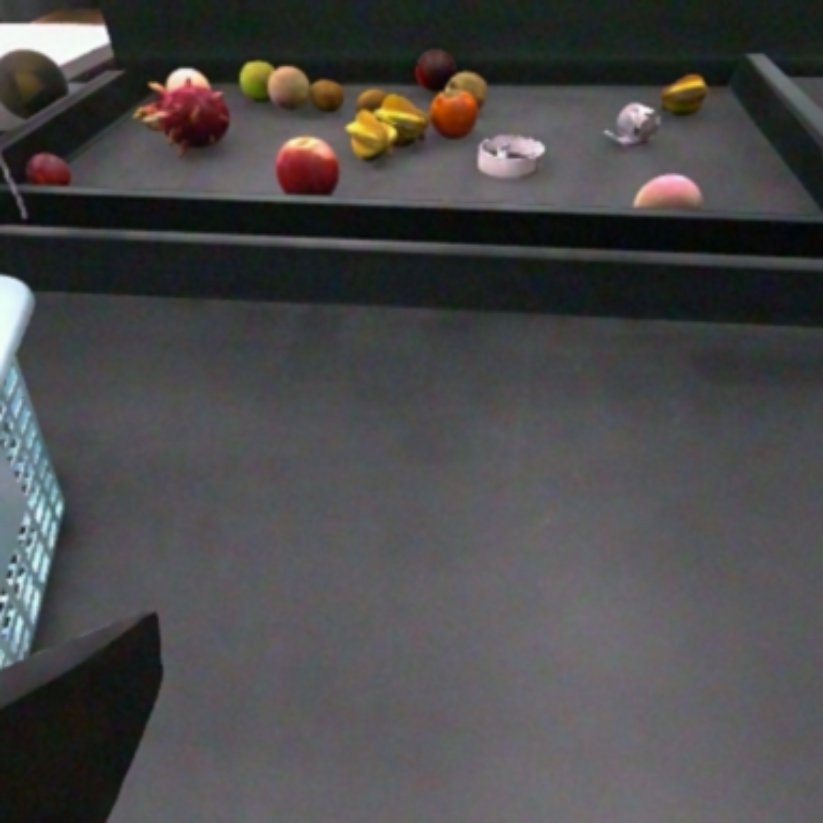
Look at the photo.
Query: Give me the side offset to the surface at [526, 787], measured from the fingertips. I need it in mm.
Result: Right: 51 millimetres.
Query: How far in the gripper's pointing direction does the surface at [526, 787] lie beyond the fingertips (mm)?
Result: Roughly 266 millimetres.
Query: I'm trying to aim at the surface at [401, 749] — tell me the sideways and up/down shift. I need it in mm.
Result: Left: 24 millimetres / down: 238 millimetres.
Query: How far away along the pointing direction is the surface at [401, 749] from the gripper fingertips (mm)?
Result: Roughly 284 millimetres.
